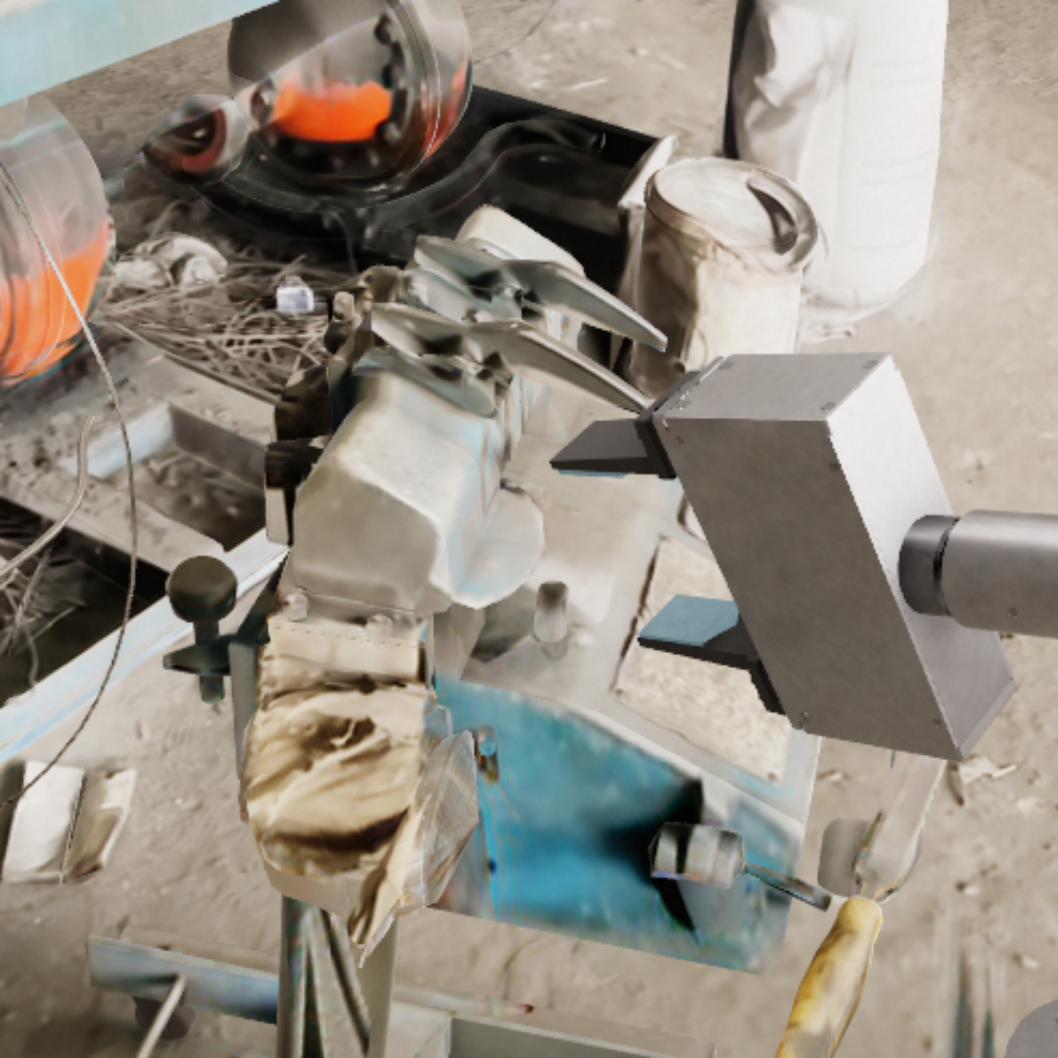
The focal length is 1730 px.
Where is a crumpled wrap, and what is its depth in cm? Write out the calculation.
Position in the image: (333, 737)
Opposite edges: (325, 909), (352, 637)
Apparent size = √((352 - 325)² + (909 - 637)²) = 273 px
Physical size ≈ 12.4 cm
Distance = focal length × physical size / apparent size = 1730 × 12.4 / 273 = 78.6 cm
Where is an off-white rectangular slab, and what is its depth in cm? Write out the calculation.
Position in the image: (46, 857)
Opposite edges: (15, 815), (113, 837)
Apparent size = √((113 - 15)² + (837 - 815)²) = 100 px
Physical size ≈ 10.9 cm
Distance = focal length × physical size / apparent size = 1730 × 10.9 / 100 = 188.6 cm
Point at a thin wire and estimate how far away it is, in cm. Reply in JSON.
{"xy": [61, 522], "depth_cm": 79.7}
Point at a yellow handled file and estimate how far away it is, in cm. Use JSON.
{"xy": [846, 953], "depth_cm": 83.2}
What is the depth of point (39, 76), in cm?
160.8
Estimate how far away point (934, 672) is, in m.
0.627
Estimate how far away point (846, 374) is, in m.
0.599
